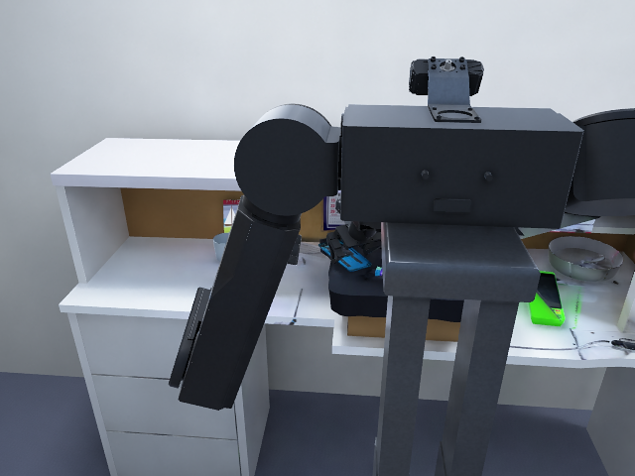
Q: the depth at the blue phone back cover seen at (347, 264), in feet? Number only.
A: 4.2
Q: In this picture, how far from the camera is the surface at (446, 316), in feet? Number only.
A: 3.9
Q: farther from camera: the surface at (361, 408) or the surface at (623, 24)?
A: surface at (361, 408)
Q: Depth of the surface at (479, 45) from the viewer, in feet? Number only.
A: 4.8
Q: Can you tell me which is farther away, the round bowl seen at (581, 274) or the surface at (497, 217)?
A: round bowl seen at (581, 274)
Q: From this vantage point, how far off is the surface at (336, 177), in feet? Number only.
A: 2.0
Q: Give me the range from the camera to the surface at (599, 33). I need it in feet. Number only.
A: 4.7
